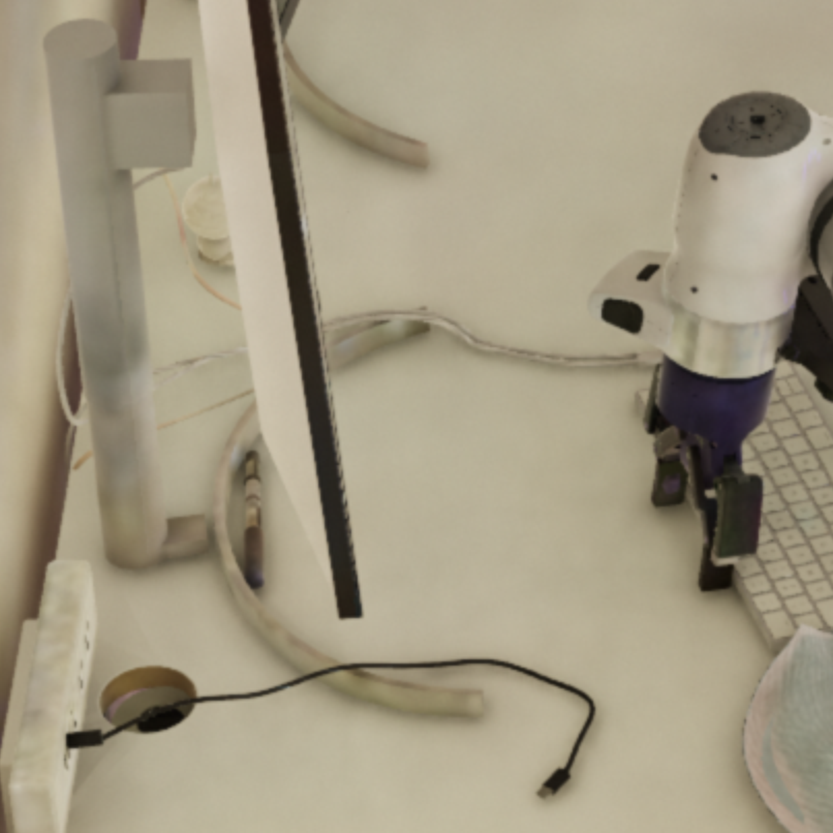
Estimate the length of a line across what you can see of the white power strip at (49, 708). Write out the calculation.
Actual size ~ 5.3 cm
Endpoints: (8, 701), (84, 714)
Apparent size = sqrt((84 - 8)**2 + (714 - 701)**2) = 77 px
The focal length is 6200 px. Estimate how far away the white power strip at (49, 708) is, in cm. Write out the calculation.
Distance from the camera = focal length * actual size / apparent size = 6200 * 5.3 / 77 = 426.8 cm
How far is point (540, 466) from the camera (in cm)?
423.4
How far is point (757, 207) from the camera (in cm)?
394.5
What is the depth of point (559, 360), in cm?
431.2
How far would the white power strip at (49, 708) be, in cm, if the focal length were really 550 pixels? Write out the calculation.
Distance from the camera = focal length * actual size / apparent size = 550 * 5.3 / 77 = 37.9 cm
